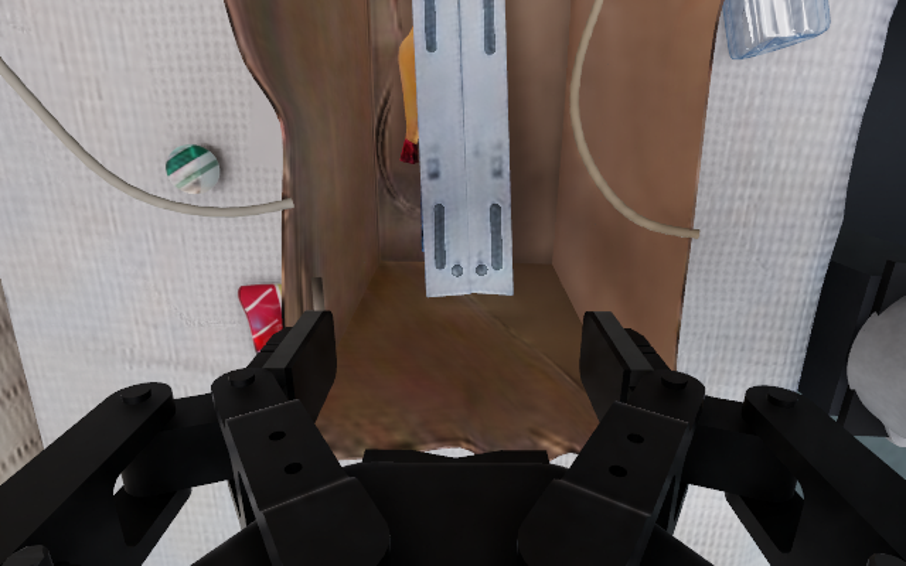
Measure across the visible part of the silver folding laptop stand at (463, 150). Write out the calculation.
Physical size ≈ 19.7 cm
Edges: (458, 4), (469, 294)
Apparent size = √((469 − 458)² + (294 − 4)²) = 290 px
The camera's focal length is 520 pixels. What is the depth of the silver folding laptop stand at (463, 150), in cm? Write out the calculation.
Depth = focal length × physical size ÷ apparent size = 520 × 19.7 ÷ 290 = 35.3 cm
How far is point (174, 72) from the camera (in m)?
0.405
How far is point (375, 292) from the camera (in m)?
0.379
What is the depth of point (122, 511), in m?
0.099
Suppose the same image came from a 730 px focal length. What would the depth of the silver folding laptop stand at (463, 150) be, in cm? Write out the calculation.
Depth = focal length × physical size ÷ apparent size = 730 × 19.7 ÷ 290 = 49.6 cm
